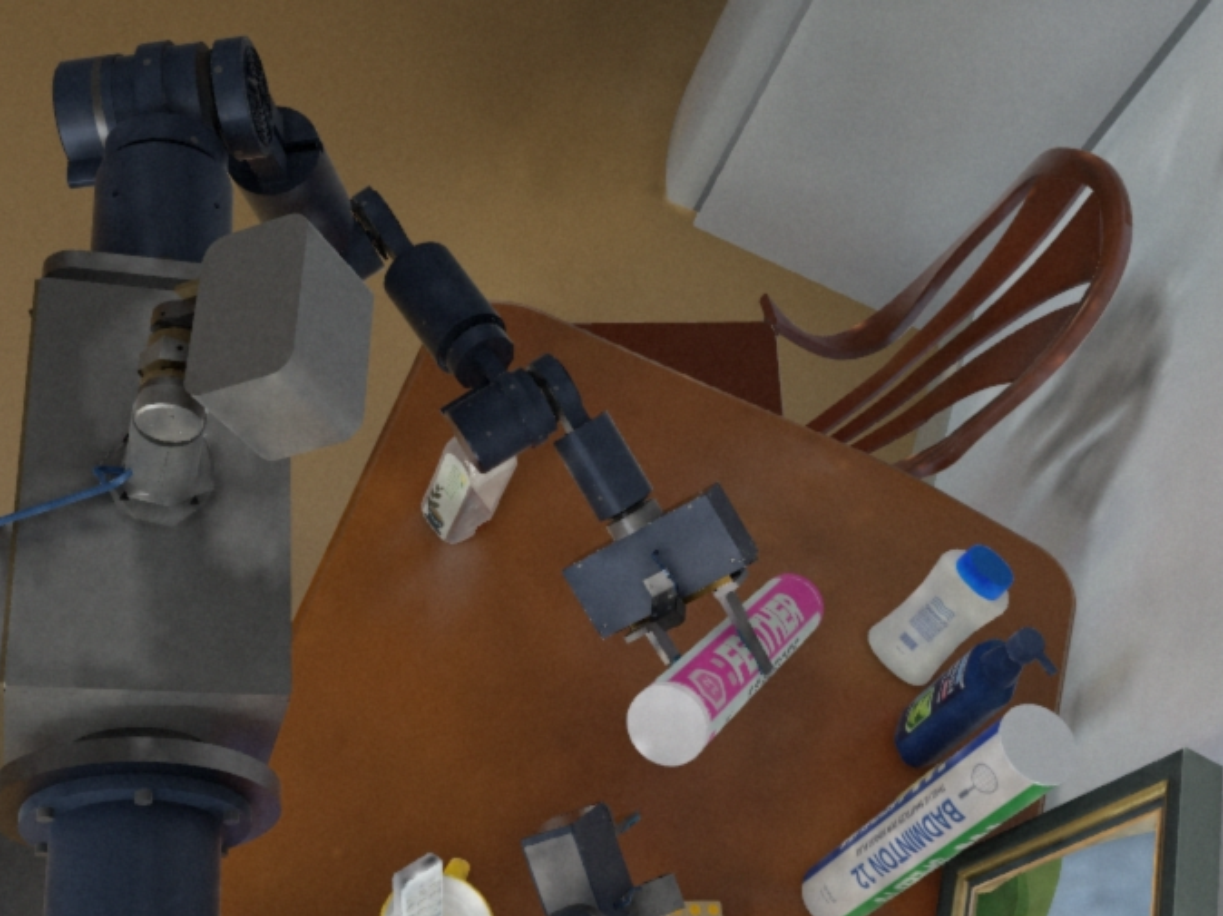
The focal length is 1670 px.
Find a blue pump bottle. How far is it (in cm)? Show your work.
Location: (989, 690)
Endpoints: (949, 667), (988, 719)
Size in the image = sqrt((988 - 949)^2 + (719 - 667)^2) = 65 px
Actual size ≈ 6.7 cm
Distance = focal length * actual size / size in the image = 1670 * 6.7 / 65 = 172.1 cm
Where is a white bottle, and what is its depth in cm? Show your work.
Location: (933, 628)
Endpoints: (918, 586), (968, 636)
Size in the image = sqrt((968 - 918)^2 + (636 - 586)^2) = 71 px
Actual size ≈ 7.2 cm
Distance = focal length * actual size / size in the image = 1670 * 7.2 / 71 = 169.4 cm
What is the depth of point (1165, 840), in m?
1.40
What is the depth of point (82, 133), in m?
1.28
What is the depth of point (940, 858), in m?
1.47
